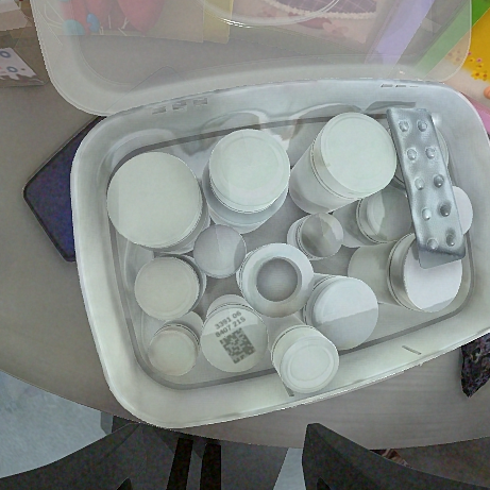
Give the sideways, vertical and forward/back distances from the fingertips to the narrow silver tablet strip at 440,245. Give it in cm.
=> Should be 10.9 cm to the right, 4.3 cm up and 7.1 cm forward.
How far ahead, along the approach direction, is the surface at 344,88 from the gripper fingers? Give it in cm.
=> That'd be 7.4 cm.
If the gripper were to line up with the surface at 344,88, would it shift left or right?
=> It's right for the surface at 344,88.
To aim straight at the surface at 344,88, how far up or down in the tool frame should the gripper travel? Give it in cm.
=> A correction of 11.8 cm up.
